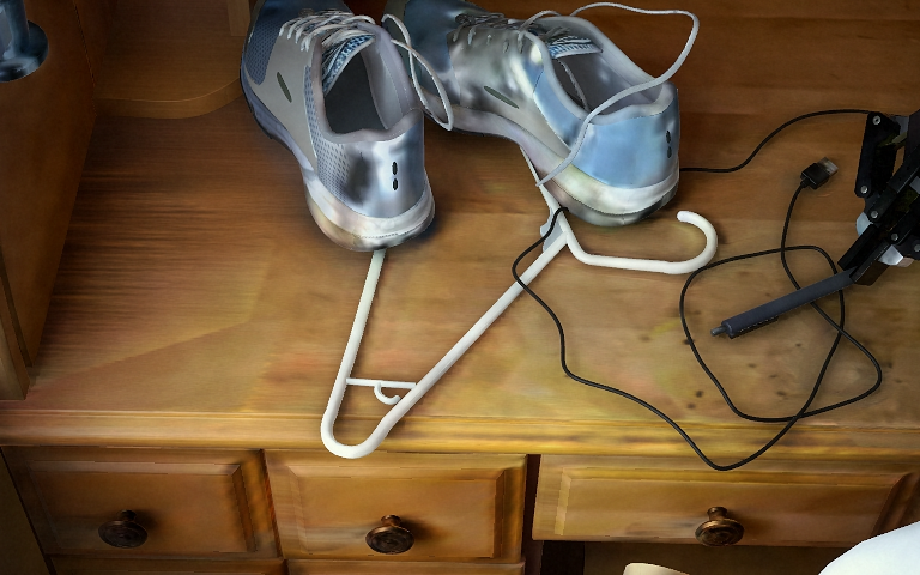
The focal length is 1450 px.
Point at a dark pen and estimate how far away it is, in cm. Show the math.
Position in the image: (763, 314)
Opposite edges: (711, 336), (851, 279)
Apparent size = sqrt((851 - 711)^2 + (336 - 279)^2) = 151 px
True size ≈ 10.7 cm
Distance from the camera = focal length * true size / apparent size = 1450 * 10.7 / 151 = 102.7 cm
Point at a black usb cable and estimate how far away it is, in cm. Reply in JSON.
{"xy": [824, 171], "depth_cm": 106.4}
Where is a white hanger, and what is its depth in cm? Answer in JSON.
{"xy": [350, 351], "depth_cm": 95.1}
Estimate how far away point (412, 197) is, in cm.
98.3
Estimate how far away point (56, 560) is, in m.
1.075
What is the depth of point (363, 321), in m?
0.970
